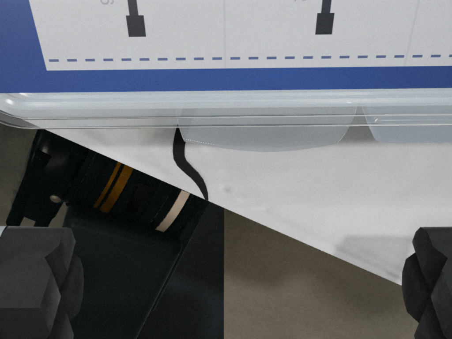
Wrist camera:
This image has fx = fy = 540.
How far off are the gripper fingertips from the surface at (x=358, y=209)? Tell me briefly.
3.0 cm away.
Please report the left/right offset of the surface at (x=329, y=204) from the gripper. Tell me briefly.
I'd say 1.8 cm right.
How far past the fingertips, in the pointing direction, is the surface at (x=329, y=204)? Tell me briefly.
1.6 cm forward.
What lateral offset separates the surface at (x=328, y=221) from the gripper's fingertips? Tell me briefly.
Probably 1.8 cm right.
